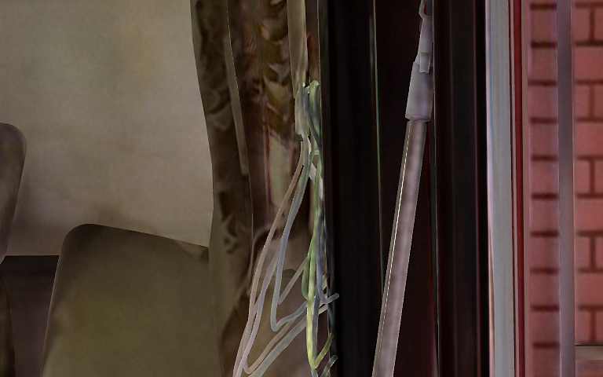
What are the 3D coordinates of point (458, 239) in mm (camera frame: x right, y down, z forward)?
(141, 45, 2172)

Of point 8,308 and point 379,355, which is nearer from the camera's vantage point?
point 379,355

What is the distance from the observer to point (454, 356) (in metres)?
2.192

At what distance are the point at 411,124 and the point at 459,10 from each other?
0.373ft

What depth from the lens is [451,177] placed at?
216.2 centimetres

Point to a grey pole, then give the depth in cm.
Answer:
[421, 76], 217.6 cm

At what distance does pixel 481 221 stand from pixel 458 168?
0.053 meters

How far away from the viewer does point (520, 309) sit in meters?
3.106

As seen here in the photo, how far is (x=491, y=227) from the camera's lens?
2234 millimetres

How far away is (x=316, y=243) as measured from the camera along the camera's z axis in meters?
2.213

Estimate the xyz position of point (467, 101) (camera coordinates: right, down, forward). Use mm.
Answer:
(147, -77, 2151)

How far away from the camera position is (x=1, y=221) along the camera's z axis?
3.238m

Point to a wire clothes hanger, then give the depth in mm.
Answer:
(308,322), 2139 mm

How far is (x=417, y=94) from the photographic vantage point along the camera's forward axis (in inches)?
85.56

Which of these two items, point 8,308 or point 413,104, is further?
point 8,308

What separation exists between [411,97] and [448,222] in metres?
0.117

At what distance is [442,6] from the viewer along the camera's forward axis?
213.6cm

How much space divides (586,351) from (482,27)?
1.297 meters
